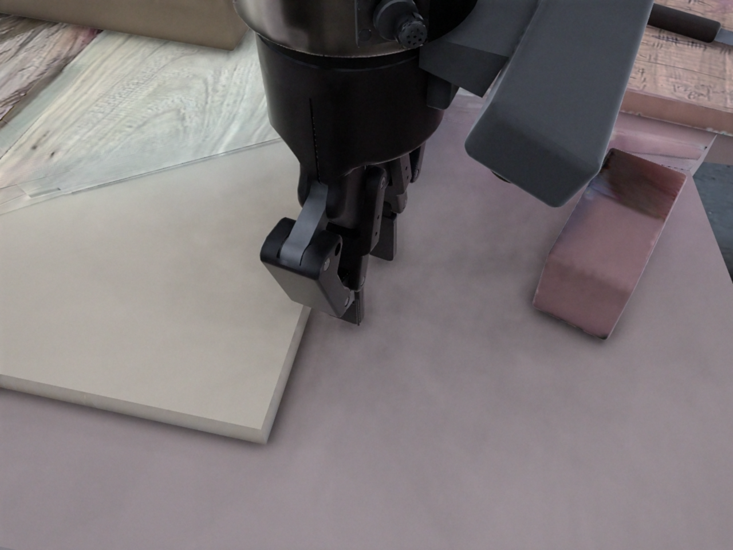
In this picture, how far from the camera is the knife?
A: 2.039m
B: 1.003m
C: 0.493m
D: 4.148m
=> C: 0.493m
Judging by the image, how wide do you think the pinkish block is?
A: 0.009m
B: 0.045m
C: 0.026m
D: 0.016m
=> B: 0.045m
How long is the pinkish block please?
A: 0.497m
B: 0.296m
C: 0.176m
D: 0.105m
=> D: 0.105m
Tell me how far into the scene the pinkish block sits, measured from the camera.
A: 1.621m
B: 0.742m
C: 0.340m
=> C: 0.340m
